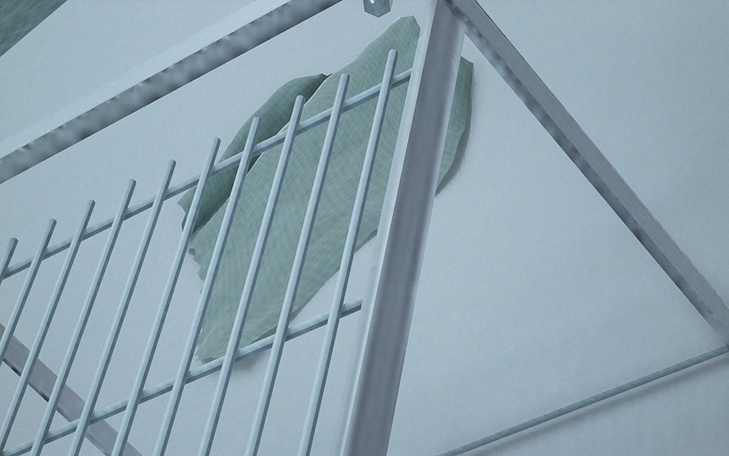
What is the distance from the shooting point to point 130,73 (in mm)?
630

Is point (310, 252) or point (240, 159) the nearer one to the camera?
point (240, 159)

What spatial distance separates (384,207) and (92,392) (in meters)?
0.10

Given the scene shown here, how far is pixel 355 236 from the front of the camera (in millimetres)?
529

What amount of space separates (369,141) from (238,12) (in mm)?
77

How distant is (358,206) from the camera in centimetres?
53.7

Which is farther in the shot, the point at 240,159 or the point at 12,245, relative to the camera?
the point at 12,245

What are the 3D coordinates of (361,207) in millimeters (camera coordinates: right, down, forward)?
(-1, -5, 537)

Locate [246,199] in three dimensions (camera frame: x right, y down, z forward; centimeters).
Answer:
(-5.2, -1.3, 92.1)

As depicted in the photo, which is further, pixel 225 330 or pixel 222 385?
pixel 225 330

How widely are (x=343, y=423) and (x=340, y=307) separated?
0.178ft

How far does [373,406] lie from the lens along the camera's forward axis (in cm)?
47.0

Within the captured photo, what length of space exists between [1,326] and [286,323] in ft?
0.72

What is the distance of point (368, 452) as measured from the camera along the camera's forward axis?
1.512ft

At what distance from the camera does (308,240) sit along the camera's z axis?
54.4 centimetres

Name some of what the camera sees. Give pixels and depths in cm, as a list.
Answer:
- metal wire shelf [401, 241]: 51.0 cm

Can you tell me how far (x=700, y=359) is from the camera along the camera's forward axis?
65.2 cm

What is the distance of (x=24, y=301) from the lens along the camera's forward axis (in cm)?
62.9
